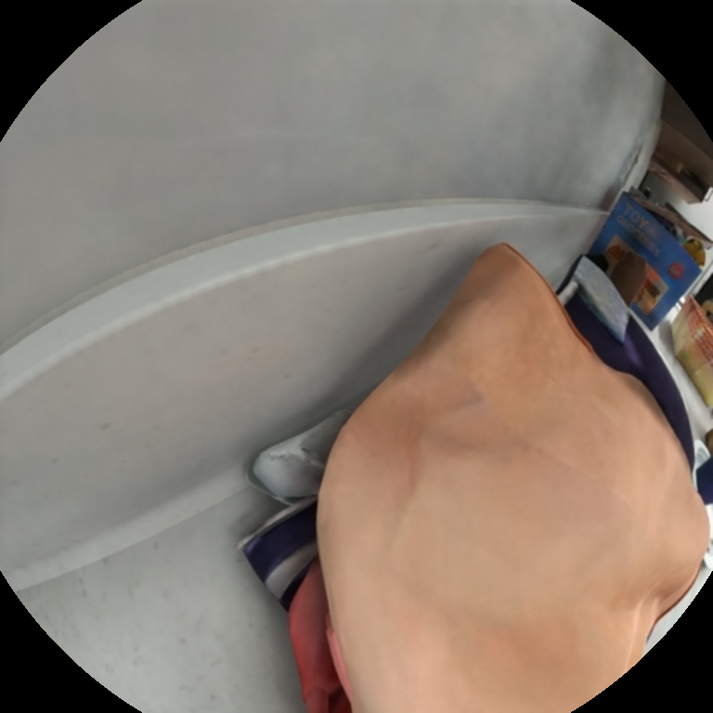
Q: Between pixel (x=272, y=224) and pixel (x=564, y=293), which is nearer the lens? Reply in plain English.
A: Pixel (x=272, y=224) sits closer.
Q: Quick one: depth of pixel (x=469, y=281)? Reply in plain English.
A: About 8.4 centimetres from the camera.
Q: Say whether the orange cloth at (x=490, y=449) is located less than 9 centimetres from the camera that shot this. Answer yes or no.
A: yes
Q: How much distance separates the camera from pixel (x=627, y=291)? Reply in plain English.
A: It's 29.1 centimetres away.
